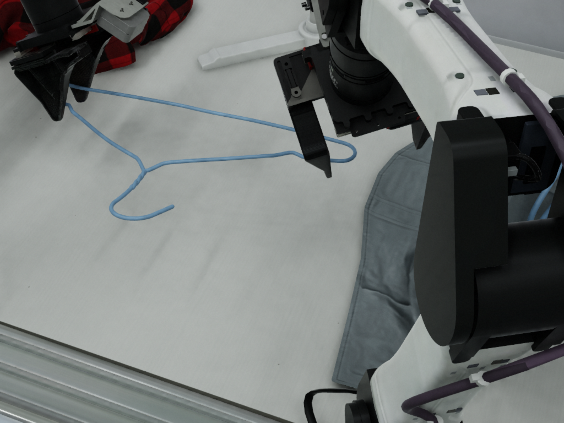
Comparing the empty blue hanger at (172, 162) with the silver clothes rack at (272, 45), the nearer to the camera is the empty blue hanger.
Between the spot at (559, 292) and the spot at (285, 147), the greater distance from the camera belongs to the spot at (285, 147).
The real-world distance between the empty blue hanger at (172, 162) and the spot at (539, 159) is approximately 52 cm.
